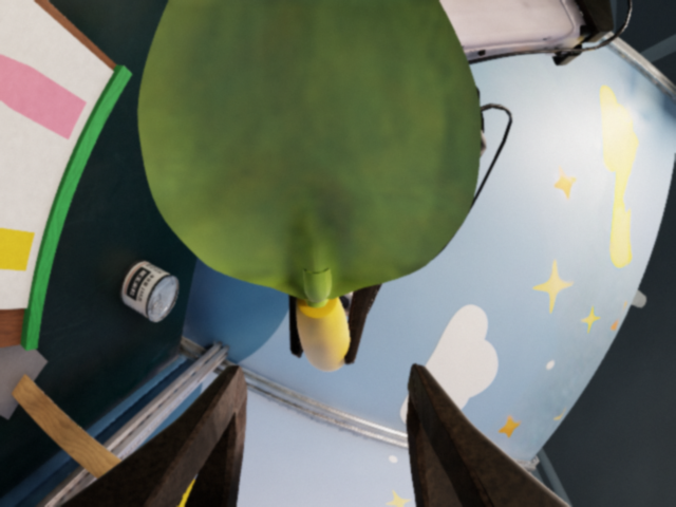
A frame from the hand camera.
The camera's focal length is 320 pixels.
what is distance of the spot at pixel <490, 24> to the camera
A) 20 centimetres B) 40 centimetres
A
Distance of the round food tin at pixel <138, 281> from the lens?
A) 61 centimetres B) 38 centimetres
B
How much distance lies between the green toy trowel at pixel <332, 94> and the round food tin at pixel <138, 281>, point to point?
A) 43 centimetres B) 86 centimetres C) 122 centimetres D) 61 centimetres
A
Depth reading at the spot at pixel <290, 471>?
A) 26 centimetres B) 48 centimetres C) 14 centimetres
B
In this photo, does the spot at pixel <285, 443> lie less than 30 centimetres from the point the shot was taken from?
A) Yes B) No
B
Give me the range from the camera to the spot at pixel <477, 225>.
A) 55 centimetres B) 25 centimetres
A
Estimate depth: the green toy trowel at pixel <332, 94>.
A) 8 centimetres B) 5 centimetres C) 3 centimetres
B
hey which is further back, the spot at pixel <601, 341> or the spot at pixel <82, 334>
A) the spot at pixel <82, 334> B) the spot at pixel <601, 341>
B
